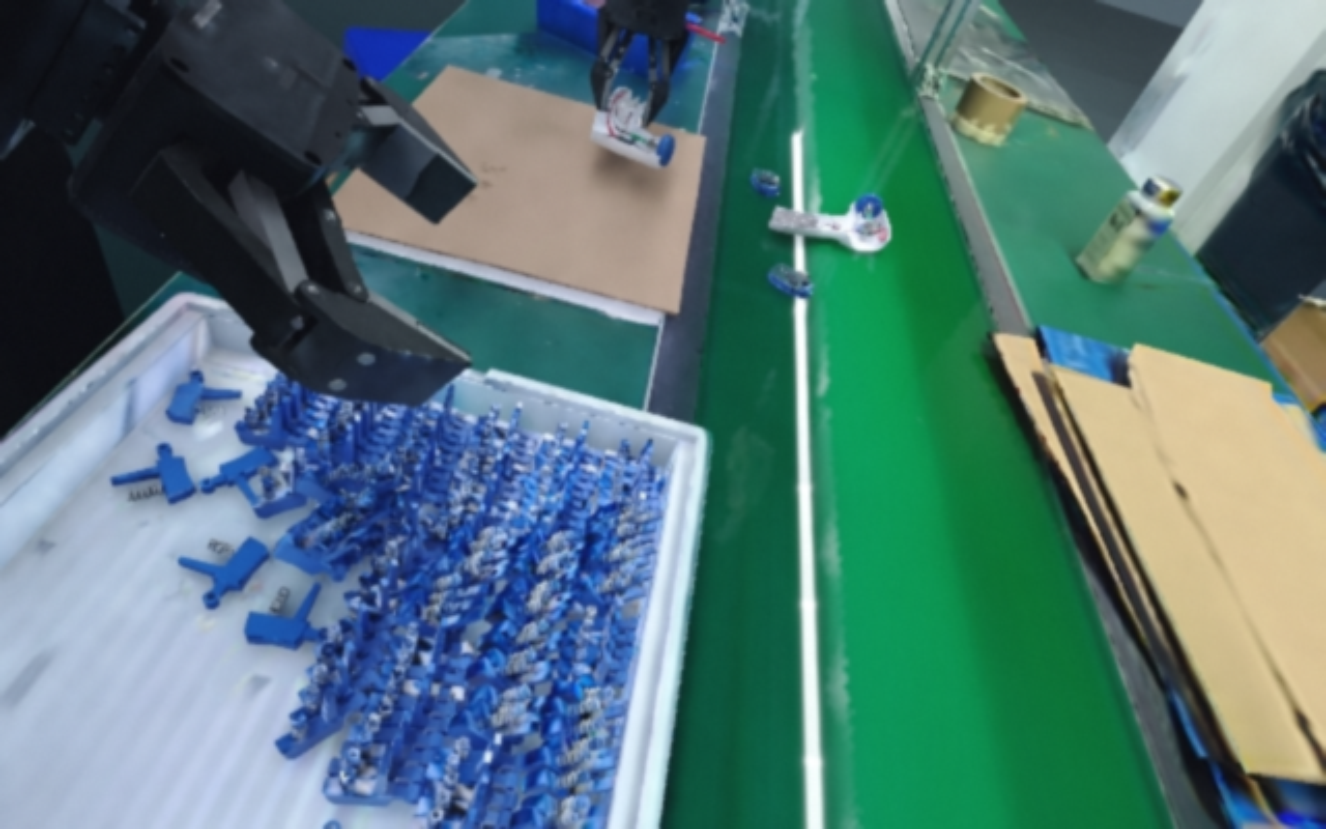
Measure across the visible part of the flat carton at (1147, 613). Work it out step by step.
Real size ≈ 35.4 cm
Endpoints: (1031, 371), (1220, 762)
Size in the image = √((1220 − 1031)² + (762 − 371)²) = 434 px
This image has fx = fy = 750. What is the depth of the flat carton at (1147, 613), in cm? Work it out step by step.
Distance from the camera = focal length × real size / size in the image = 750 × 35.4 / 434 = 61.2 cm
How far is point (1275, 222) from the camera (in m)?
1.94
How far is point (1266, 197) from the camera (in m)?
1.94
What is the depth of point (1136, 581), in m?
0.55
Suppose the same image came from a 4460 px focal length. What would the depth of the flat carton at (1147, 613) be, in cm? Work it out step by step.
Distance from the camera = focal length × real size / size in the image = 4460 × 35.4 / 434 = 363.8 cm
